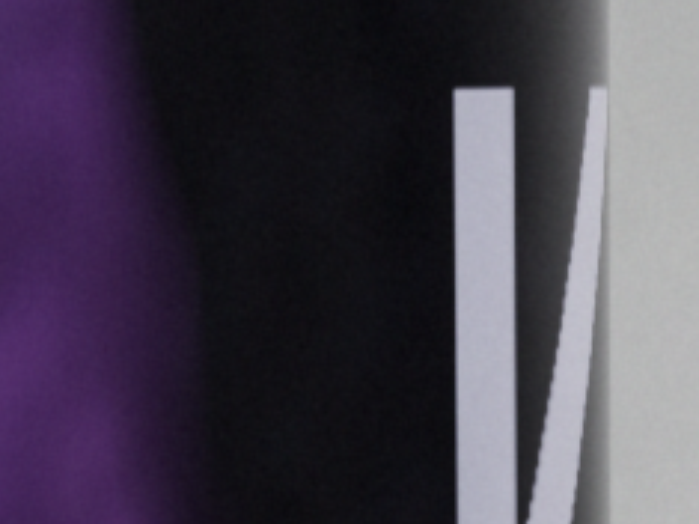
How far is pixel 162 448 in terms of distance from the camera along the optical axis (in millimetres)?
73

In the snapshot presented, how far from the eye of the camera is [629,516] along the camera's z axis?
35.6 centimetres

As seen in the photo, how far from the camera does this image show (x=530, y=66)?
0.083 metres

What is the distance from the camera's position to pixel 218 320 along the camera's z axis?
0.074 m

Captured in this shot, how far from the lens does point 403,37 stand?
78mm

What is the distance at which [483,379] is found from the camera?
8.1 cm

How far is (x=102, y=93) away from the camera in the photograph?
0.072 meters
